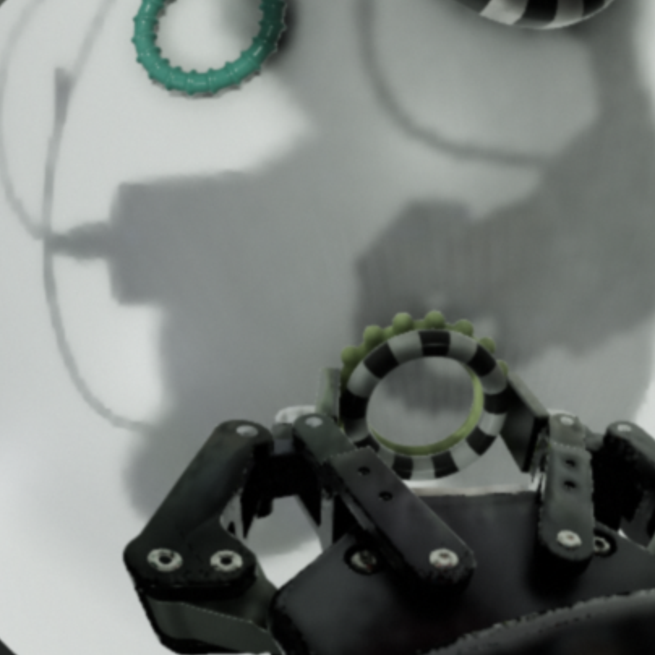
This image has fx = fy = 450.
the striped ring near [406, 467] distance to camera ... 15.5 cm
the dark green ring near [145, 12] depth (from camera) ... 13.5 cm
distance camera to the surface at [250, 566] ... 7.1 cm
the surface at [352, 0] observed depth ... 14.3 cm
